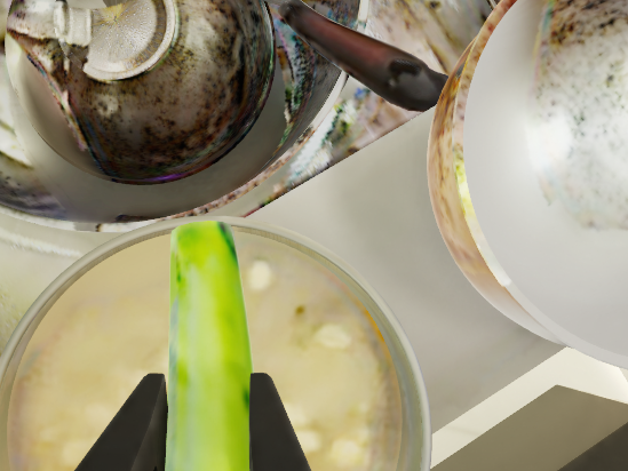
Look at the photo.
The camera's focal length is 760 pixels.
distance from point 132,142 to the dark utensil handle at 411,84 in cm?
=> around 16.5cm
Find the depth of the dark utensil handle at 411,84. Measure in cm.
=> around 40.6cm
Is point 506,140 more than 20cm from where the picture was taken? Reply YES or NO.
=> YES
